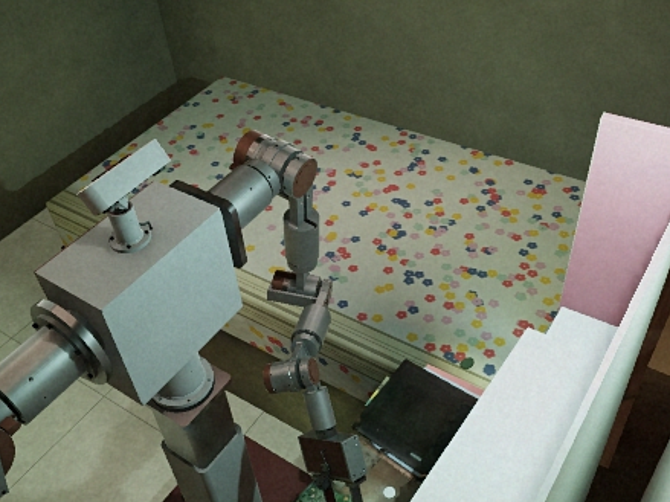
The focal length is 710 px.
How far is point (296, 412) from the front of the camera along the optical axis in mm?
2556

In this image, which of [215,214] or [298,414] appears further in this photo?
[298,414]

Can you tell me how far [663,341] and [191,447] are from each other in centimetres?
103.0

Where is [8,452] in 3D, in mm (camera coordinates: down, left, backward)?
(294, 478, -1019)

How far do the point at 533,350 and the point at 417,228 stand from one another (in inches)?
43.47

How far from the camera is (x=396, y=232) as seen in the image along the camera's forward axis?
241.7 centimetres

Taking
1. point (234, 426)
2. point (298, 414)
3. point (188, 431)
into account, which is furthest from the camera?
point (298, 414)

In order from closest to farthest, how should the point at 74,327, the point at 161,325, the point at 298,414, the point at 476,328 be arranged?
the point at 74,327, the point at 161,325, the point at 476,328, the point at 298,414

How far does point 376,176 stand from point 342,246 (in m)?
0.40

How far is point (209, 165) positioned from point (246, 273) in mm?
651

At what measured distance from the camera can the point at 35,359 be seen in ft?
3.56

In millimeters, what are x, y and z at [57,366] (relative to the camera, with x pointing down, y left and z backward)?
(182, 437, -1099)

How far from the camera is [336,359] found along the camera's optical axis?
2157 mm

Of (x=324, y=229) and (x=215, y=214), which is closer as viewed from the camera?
(x=215, y=214)

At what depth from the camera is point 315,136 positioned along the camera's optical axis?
113.22 inches

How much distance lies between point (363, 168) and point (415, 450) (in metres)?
1.26

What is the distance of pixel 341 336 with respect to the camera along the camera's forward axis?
2098 mm

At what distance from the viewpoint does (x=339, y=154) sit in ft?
9.09

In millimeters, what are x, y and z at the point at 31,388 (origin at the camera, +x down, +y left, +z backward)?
(210, 465, -1069)

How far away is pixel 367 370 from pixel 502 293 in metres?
0.48

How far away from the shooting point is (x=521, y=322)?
6.863ft

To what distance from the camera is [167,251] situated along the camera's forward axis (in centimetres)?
117.2

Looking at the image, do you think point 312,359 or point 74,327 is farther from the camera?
point 312,359
